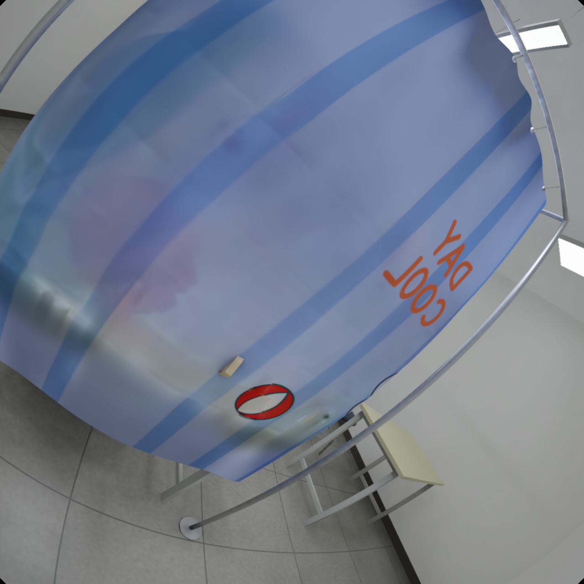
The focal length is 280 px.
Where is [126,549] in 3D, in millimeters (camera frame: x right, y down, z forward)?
(-595, 926, 579)

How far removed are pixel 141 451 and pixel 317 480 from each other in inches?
57.77

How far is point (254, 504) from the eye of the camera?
1259 mm

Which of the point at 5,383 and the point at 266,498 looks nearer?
the point at 5,383

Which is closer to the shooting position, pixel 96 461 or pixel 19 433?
pixel 19 433

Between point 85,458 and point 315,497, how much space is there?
53.46 inches

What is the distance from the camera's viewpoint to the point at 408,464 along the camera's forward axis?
1391mm

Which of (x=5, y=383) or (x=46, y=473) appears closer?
(x=46, y=473)

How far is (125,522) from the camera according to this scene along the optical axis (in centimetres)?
67.7

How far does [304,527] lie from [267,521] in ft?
1.048

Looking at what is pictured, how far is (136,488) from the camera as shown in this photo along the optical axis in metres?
0.843

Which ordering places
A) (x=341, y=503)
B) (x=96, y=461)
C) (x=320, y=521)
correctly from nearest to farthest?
(x=96, y=461), (x=341, y=503), (x=320, y=521)

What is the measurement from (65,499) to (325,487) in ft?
6.237

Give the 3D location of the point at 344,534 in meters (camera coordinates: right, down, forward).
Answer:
(0.387, 1.779, 1.508)

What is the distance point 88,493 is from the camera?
654mm

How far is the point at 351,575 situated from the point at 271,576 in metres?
0.739

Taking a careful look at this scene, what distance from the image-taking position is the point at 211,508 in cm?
104.4

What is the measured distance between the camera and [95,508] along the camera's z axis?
0.628 metres

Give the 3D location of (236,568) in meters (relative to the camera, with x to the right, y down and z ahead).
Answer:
(-0.250, 1.245, 0.815)

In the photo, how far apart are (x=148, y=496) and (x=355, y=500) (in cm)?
111.5

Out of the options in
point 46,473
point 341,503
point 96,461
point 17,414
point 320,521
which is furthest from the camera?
point 320,521

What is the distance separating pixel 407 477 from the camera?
1214 mm

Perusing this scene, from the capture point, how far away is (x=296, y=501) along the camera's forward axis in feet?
4.970
